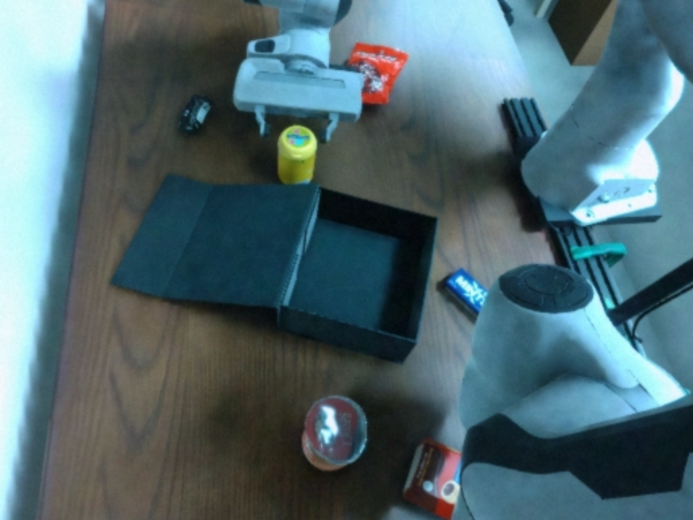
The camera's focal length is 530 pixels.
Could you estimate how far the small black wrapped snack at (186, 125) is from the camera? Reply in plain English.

The camera is separated from the small black wrapped snack at (186, 125) by 863 millimetres.

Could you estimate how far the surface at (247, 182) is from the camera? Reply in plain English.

The camera is separated from the surface at (247, 182) by 842 millimetres.

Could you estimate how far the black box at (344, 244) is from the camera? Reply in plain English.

The camera is separated from the black box at (344, 244) by 805 millimetres.

